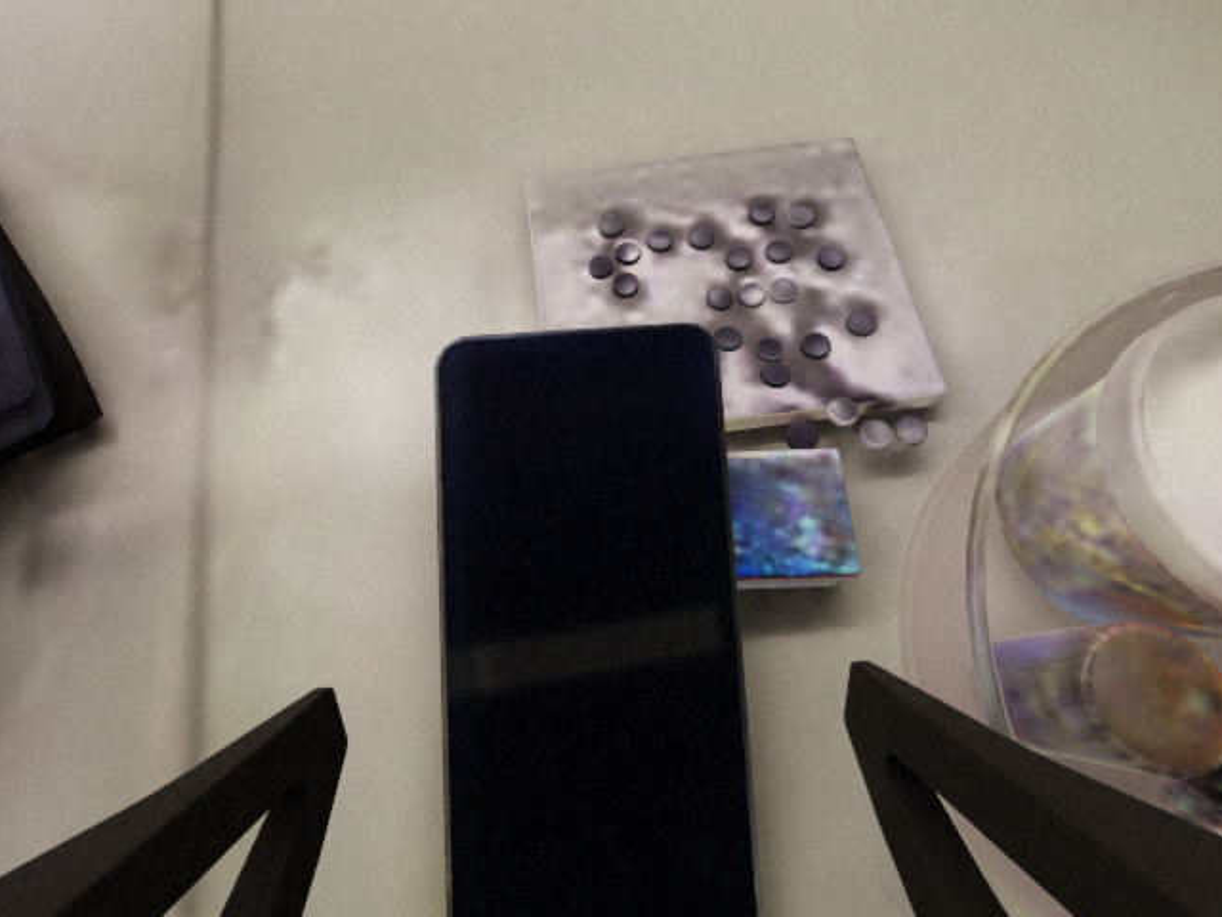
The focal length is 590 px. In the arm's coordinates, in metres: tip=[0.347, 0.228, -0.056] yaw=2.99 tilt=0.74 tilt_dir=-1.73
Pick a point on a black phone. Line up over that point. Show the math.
Black phone: at (579, 465)
Going straight down, the gripper lands at: (594, 694)
Gap right in the picture ≈ 0.000 m
Gap up in the picture ≈ 0.056 m
Picture right, in the arm's axes = (cos(yaw), sin(yaw)) = (cos(2.99), sin(2.99)) = (-0.989, 0.151)
Picture up, in the arm's axes = (-sin(yaw), cos(yaw)) = (-0.151, -0.989)
Move = gap right * picture right + gap up * picture up = 0.000 * (-0.989, 0.151) + 0.056 * (-0.151, -0.989) = (-0.008, -0.055) m
New position = tip + move = (0.347, 0.228) + (-0.008, -0.055) = (0.339, 0.173) m
Distance to move = sqrt((-0.008)^2 + (-0.055)^2) = 0.056 m
Lined up before the move (within 0.02 m)? 0.056 >= 0.02, so no
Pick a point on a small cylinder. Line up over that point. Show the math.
Small cylinder: at (1180, 728)
Going straight down, the gripper lands at: (594, 694)
Gap right in the picture ≈ 0.117 m
Gap up in the picture ≈ -0.011 m
Picture right, in the arm's axes = (cos(yaw), sin(yaw)) = (cos(2.99), sin(2.99)) = (-0.989, 0.151)
Picture up, in the arm's axes = (-sin(yaw), cos(yaw)) = (-0.151, -0.989)
Move = gap right * picture right + gap up * picture up = 0.117 * (-0.989, 0.151) + (-0.011) * (-0.151, -0.989) = (-0.114, 0.029) m
New position = tip + move = (0.347, 0.228) + (-0.114, 0.029) = (0.233, 0.257) m
Distance to move = sqrt((-0.114)^2 + 0.029^2) = 0.118 m
Lined up before the move (within 0.02 m)? 0.118 >= 0.02, so no
